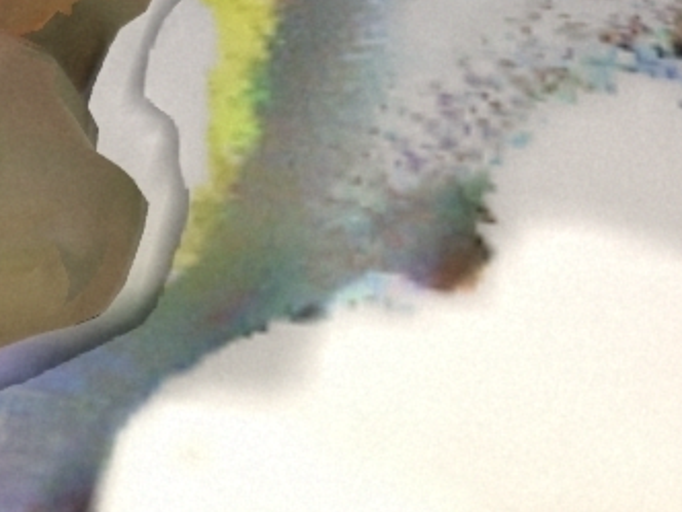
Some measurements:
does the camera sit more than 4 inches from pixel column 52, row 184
Yes
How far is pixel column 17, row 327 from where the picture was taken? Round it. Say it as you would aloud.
Six inches
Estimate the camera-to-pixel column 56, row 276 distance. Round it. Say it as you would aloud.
Six inches
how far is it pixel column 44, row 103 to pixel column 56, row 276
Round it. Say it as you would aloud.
Two inches
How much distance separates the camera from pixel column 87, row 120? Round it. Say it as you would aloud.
Eight inches
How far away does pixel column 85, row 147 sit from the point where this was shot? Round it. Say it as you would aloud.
Six inches
